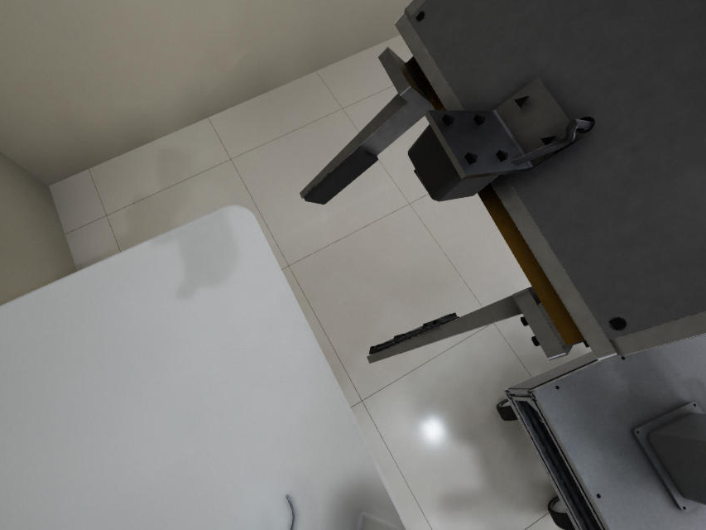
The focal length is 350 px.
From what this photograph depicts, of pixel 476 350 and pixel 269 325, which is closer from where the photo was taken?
pixel 269 325

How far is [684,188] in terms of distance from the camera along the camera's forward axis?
0.11 metres

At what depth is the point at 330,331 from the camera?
1.36 metres

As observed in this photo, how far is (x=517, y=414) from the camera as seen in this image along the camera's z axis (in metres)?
1.08

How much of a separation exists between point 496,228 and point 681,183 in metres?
1.53

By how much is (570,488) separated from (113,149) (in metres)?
2.07

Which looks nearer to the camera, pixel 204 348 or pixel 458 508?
pixel 204 348

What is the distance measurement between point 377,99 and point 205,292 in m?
1.45

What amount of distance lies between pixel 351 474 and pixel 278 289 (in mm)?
329

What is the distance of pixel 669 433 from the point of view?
87.8cm

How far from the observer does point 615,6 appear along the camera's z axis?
12.0cm

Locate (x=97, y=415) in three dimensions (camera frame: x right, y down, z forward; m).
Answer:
(-0.429, 0.251, 0.559)

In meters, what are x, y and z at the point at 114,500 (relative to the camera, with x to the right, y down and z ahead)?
(-0.373, 0.367, 0.523)

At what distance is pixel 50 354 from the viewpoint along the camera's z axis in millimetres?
584

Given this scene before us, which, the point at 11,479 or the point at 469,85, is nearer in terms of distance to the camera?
the point at 469,85

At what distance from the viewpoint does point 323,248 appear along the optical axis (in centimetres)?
147.2

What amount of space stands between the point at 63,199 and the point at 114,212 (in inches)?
9.89

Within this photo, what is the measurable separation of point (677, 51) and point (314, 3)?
5.648ft

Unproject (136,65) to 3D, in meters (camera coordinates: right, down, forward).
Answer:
(-0.822, -0.752, 1.272)

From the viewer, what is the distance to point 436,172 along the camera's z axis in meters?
0.12

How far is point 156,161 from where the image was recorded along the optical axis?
5.112 ft

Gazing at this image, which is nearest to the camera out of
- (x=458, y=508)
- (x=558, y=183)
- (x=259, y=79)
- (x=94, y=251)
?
(x=558, y=183)

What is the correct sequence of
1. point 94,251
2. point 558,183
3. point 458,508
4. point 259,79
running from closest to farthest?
point 558,183, point 458,508, point 94,251, point 259,79
